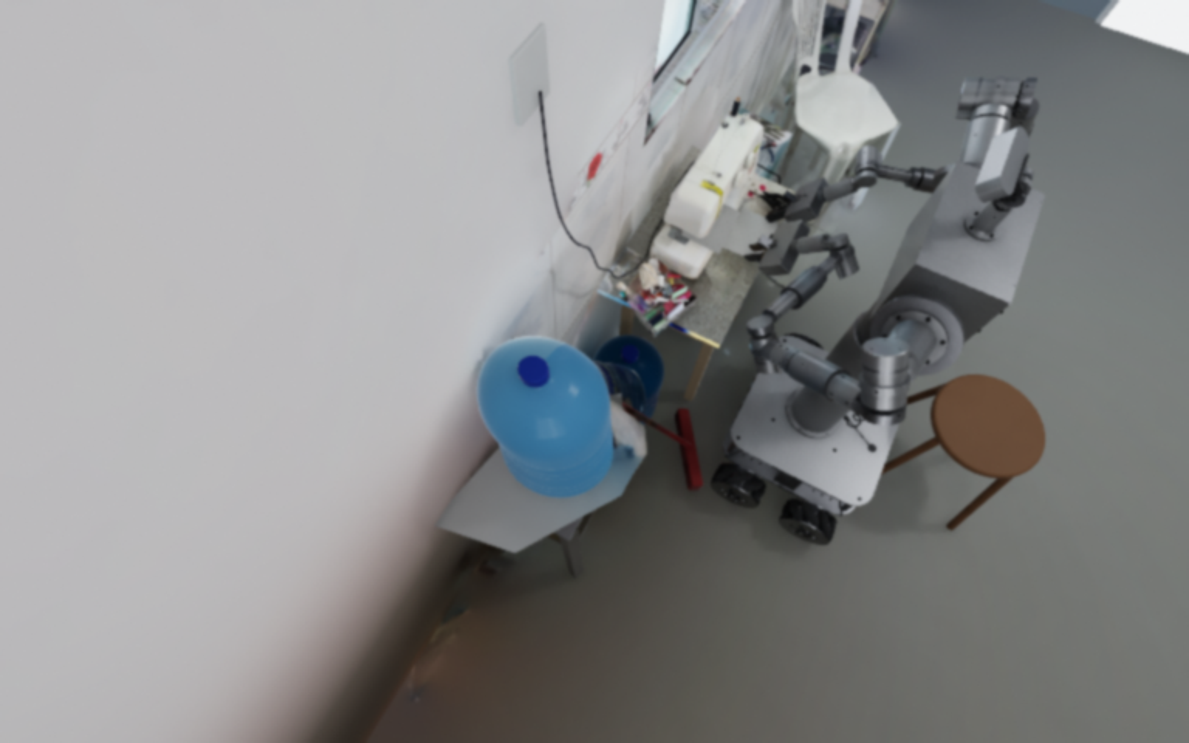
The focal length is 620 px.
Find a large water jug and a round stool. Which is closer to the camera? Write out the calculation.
Large water jug: at (547, 443), depth ≈ 112.8 cm
Round stool: at (1008, 448), depth ≈ 188.1 cm
Comparison: 112.8 < 188.1
Answer: large water jug
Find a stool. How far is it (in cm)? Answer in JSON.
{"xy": [573, 554], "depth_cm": 174.0}
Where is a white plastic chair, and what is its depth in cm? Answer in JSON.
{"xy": [841, 107], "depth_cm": 249.2}
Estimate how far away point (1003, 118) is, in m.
1.38
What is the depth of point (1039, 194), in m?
1.24
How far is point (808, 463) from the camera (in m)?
2.03
